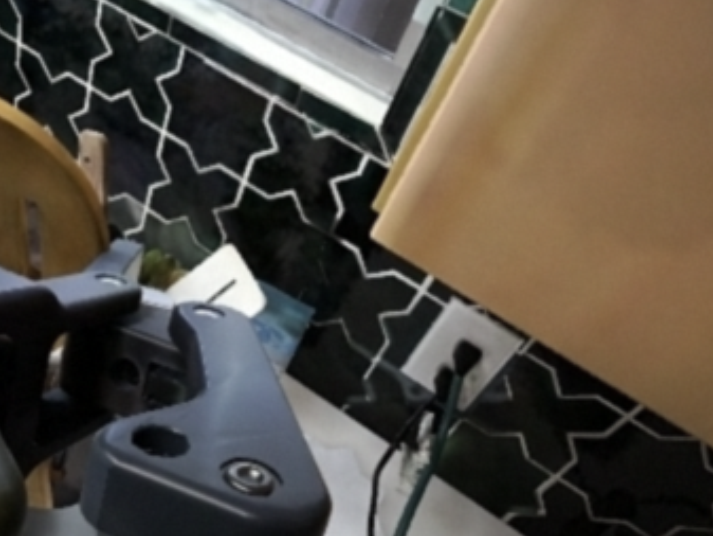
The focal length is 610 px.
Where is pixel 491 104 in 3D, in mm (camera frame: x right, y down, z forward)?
(42, -52, 202)

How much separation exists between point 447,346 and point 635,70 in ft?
1.536

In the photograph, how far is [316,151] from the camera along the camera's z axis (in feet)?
1.934

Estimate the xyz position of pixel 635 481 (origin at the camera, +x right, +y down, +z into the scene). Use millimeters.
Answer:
(259, 202, 633)

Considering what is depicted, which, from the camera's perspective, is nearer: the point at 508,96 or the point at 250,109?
the point at 508,96

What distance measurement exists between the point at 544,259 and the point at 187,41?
1.585ft

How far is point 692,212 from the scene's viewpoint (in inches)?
7.77

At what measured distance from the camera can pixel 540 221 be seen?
0.215 metres

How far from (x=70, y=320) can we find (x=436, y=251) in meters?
0.164

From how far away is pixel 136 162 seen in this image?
0.679m

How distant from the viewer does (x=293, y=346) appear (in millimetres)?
610

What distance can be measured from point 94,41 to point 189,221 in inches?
8.67

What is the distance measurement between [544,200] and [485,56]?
50mm

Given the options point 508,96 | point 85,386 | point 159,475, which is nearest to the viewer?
point 159,475

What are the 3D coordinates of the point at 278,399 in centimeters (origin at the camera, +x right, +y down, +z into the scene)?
(-1.0, 1.7, 7.8)

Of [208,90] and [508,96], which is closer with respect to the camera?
[508,96]

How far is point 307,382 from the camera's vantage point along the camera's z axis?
739 millimetres

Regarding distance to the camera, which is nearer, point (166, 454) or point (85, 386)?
point (166, 454)

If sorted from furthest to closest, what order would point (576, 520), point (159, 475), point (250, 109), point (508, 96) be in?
point (576, 520) → point (250, 109) → point (508, 96) → point (159, 475)

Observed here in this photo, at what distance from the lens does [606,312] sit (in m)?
0.222

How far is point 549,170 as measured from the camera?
8.11 inches

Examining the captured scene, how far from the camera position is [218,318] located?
10.0cm

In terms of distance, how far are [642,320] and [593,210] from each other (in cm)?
4.2
